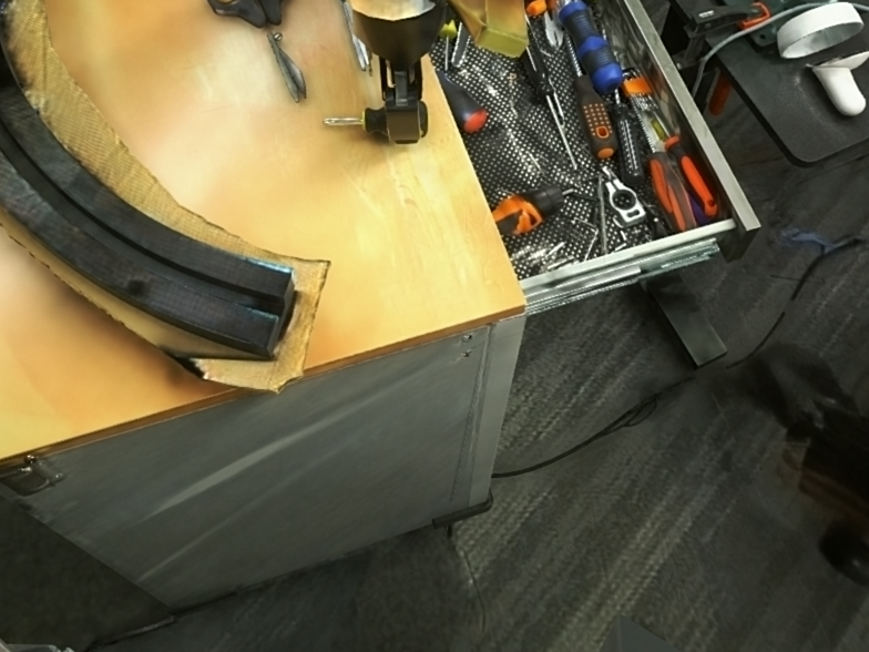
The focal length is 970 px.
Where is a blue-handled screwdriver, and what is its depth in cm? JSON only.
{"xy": [596, 65], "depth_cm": 108.0}
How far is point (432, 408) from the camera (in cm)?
98.6
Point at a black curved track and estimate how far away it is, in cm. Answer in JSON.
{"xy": [222, 307], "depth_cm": 73.0}
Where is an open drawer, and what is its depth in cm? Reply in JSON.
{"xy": [654, 257], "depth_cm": 97.2}
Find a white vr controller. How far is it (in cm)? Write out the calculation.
Position in the image: (814, 23)
Edges: (778, 43), (858, 15)
Span in pixels = sqrt((858 - 778)^2 + (43 - 15)^2) = 85 px
Actual span: about 9.1 cm
Depth = focal length * actual span / span in pixels = 970 * 9.1 / 85 = 103.8 cm
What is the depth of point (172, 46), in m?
0.946
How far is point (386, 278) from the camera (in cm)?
83.9
